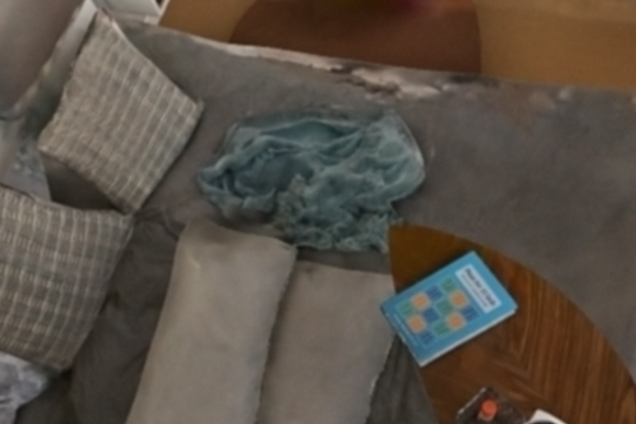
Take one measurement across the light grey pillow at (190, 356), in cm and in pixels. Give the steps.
Actual span ≈ 32.9 cm
Edges: (150, 345), (263, 377)
Span in the image = sqrt((263 - 150)^2 + (377 - 345)^2) = 117 px
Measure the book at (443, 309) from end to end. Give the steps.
Actual span ≈ 24.2 cm
Edges: (399, 336), (497, 279)
Span in the image = sqrt((497 - 399)^2 + (336 - 279)^2) = 113 px
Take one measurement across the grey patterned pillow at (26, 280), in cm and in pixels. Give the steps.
Actual span ≈ 45.5 cm
Edges: (7, 353), (48, 200)
Span in the image = sqrt((48 - 7)^2 + (353 - 200)^2) = 158 px
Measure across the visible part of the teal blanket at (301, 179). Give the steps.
Actual span ≈ 72.0 cm
Edges: (197, 178), (423, 182)
Span in the image = sqrt((423 - 197)^2 + (182 - 178)^2) = 226 px
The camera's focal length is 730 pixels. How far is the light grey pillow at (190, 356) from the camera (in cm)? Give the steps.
Depth = focal length * actual span / span in the image = 730 * 32.9 / 117 = 205.3 cm
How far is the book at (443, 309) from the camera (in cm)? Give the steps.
Depth = focal length * actual span / span in the image = 730 * 24.2 / 113 = 156.3 cm
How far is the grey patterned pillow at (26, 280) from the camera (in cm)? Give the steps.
Depth = focal length * actual span / span in the image = 730 * 45.5 / 158 = 210.2 cm
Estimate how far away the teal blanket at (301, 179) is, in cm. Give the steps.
Depth = focal length * actual span / span in the image = 730 * 72.0 / 226 = 232.6 cm
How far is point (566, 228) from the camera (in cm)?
208.5
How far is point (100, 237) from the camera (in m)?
2.171
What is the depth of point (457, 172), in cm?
222.3
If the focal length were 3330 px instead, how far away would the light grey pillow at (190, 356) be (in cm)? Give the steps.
Depth = focal length * actual span / span in the image = 3330 * 32.9 / 117 = 936.4 cm
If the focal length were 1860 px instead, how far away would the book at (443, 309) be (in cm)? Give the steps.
Depth = focal length * actual span / span in the image = 1860 * 24.2 / 113 = 398.3 cm
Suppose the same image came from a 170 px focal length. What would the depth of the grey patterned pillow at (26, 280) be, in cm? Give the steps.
Depth = focal length * actual span / span in the image = 170 * 45.5 / 158 = 49.0 cm
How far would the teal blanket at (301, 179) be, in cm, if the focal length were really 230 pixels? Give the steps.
Depth = focal length * actual span / span in the image = 230 * 72.0 / 226 = 73.3 cm
